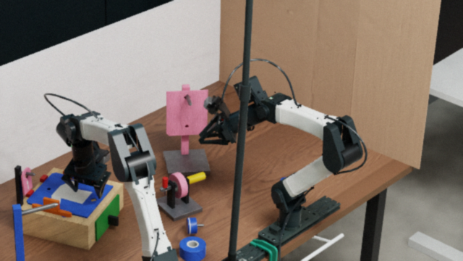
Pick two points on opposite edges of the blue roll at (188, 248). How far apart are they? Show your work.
Real size ≈ 7.3 cm
Edges: (179, 248), (206, 248)
Size in the image = 206 - 179 = 27 px
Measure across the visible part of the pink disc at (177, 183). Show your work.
Real size ≈ 7.0 cm
Edges: (174, 173), (183, 196)
Size in the image = sqrt((183 - 174)^2 + (196 - 173)^2) = 25 px
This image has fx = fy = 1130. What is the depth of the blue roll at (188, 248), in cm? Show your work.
Distance from the camera = focal length * real size / size in the image = 1130 * 7.3 / 27 = 305.5 cm
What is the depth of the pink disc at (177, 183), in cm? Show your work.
Distance from the camera = focal length * real size / size in the image = 1130 * 7.0 / 25 = 316.4 cm
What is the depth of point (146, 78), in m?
3.70
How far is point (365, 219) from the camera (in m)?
3.67
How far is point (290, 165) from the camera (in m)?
3.53
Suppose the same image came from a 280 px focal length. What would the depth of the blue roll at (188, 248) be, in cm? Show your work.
Distance from the camera = focal length * real size / size in the image = 280 * 7.3 / 27 = 75.7 cm
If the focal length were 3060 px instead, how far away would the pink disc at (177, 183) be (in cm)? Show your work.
Distance from the camera = focal length * real size / size in the image = 3060 * 7.0 / 25 = 856.8 cm
